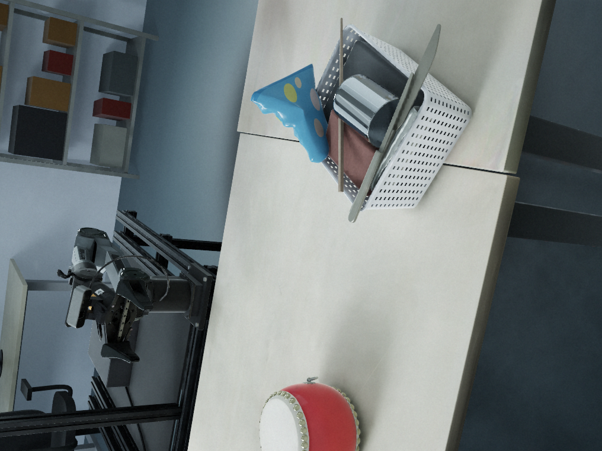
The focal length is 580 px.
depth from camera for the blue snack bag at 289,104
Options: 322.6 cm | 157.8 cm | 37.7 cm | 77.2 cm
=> 77.2 cm
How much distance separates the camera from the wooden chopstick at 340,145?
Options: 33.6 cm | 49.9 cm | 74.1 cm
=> 74.1 cm
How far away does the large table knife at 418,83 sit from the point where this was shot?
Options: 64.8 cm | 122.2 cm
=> 64.8 cm
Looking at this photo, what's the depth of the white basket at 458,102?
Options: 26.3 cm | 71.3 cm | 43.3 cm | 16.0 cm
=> 71.3 cm
